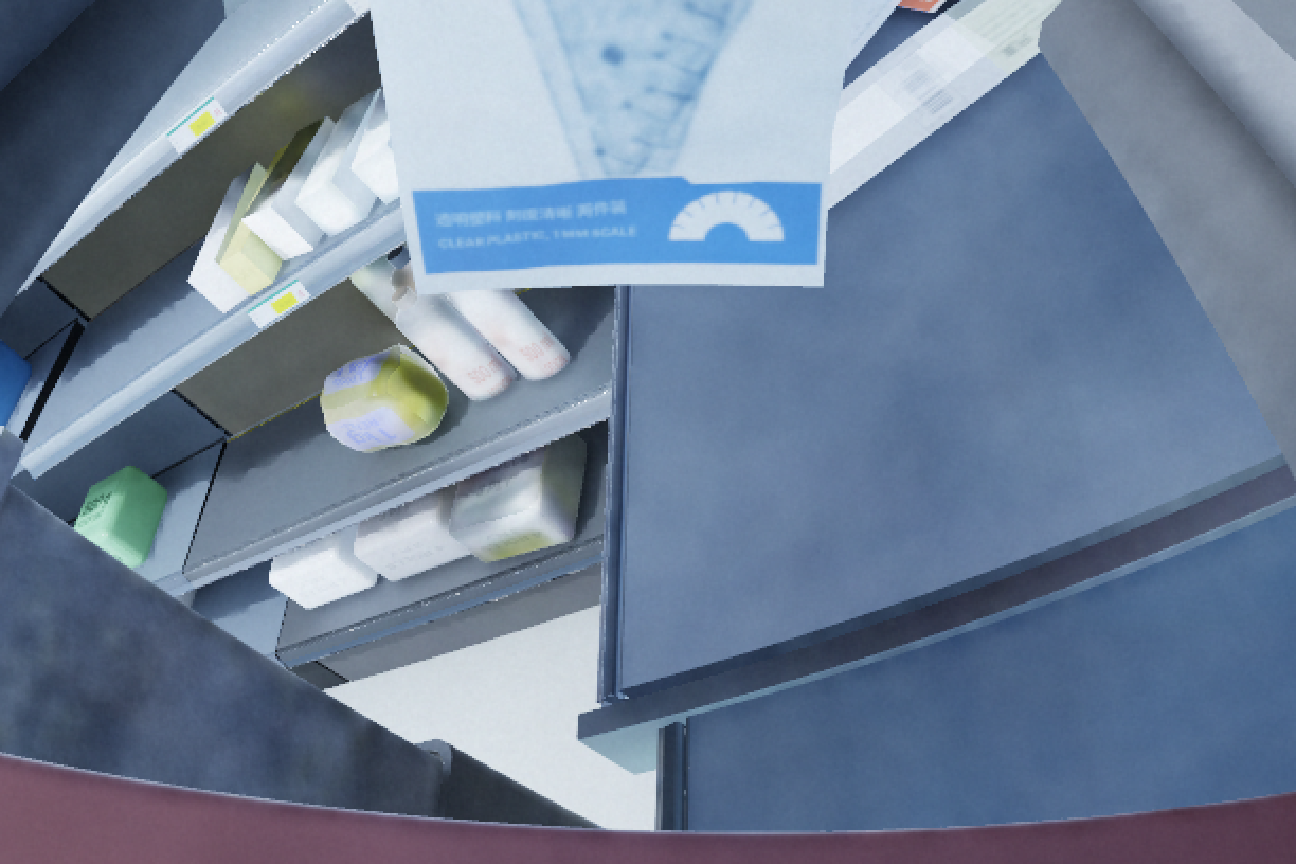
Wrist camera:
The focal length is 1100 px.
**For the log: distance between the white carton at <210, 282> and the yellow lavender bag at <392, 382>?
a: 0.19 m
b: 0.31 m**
b: 0.31 m

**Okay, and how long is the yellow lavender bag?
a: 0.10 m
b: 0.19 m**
b: 0.19 m

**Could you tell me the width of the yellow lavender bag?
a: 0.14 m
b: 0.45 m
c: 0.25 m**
a: 0.14 m

